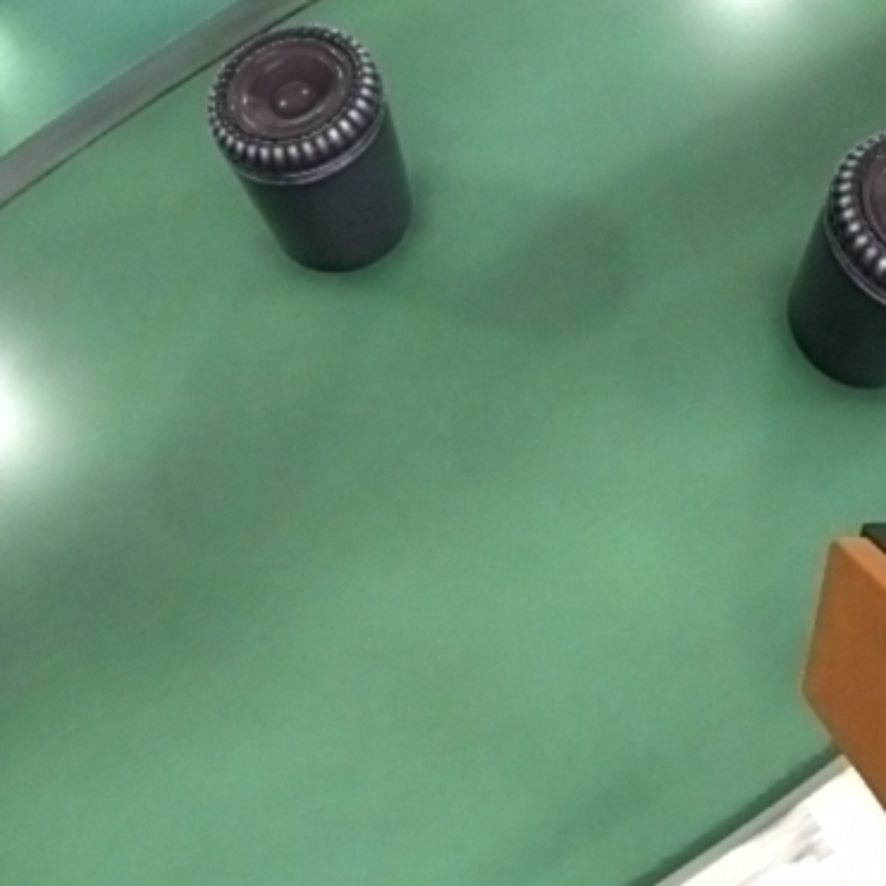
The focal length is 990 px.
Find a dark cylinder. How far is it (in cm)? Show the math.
Pixel: (268, 113)
Opposite edges: (241, 188), (391, 113)
Span in pixels = √((391 - 241)² + (188 - 113)²) = 168 px
Real span ≈ 5.9 cm
Distance from the camera = focal length × real span / span in pixels = 990 × 5.9 / 168 = 34.8 cm
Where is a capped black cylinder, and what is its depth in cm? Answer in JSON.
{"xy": [858, 275], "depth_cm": 27.2}
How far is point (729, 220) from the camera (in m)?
0.366
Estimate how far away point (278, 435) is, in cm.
37.8
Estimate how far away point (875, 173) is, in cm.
26.9
